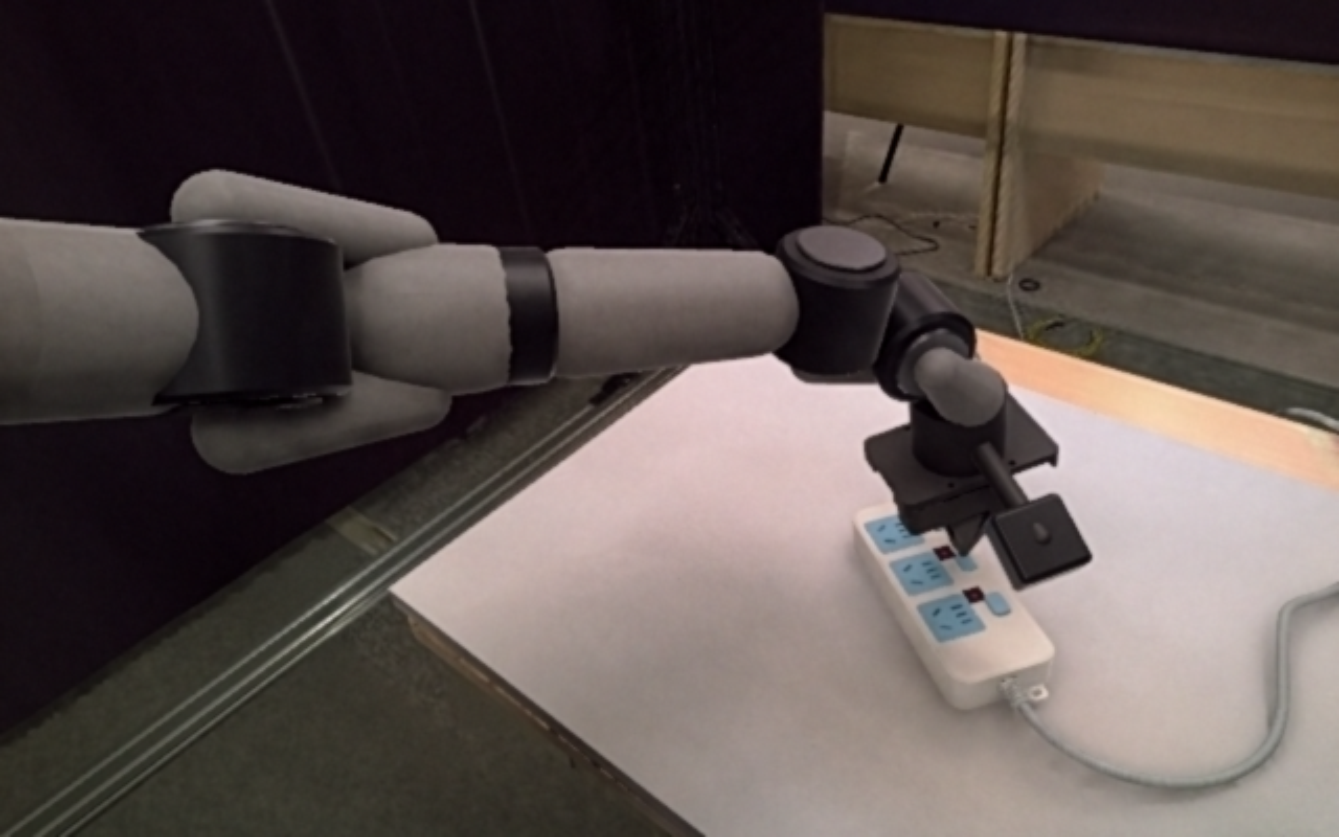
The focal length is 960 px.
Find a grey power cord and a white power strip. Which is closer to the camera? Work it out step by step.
Grey power cord: at (1245, 766), depth ≈ 54.1 cm
White power strip: at (932, 599), depth ≈ 63.3 cm
Depths: 54.1 < 63.3
Closer to the camera: grey power cord
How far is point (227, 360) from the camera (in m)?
0.338
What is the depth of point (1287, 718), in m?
0.560
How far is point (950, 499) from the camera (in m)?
0.571
